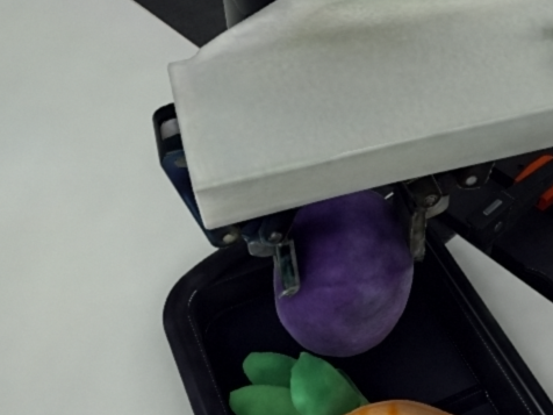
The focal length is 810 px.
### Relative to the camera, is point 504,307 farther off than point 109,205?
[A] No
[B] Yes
[A]

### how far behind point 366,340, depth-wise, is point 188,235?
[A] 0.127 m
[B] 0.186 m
[A]

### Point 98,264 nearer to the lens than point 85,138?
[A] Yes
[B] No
[A]

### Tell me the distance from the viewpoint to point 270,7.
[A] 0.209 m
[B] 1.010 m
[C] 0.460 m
[A]

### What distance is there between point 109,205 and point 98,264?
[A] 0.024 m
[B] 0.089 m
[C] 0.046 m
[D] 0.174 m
[C]

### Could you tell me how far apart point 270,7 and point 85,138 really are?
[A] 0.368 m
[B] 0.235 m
[A]

